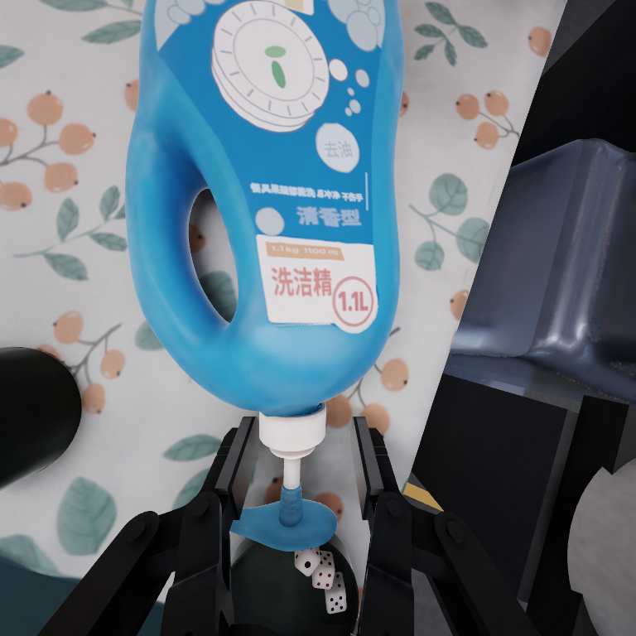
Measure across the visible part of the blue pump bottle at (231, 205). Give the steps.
Real size ≈ 12.2 cm
Edge pixels: (125, 203), (396, 209)
Size in the image = √((396 - 125)² + (209 - 203)²) = 271 px
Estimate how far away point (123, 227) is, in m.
0.15
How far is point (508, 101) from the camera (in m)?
0.18
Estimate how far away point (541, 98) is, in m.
0.34
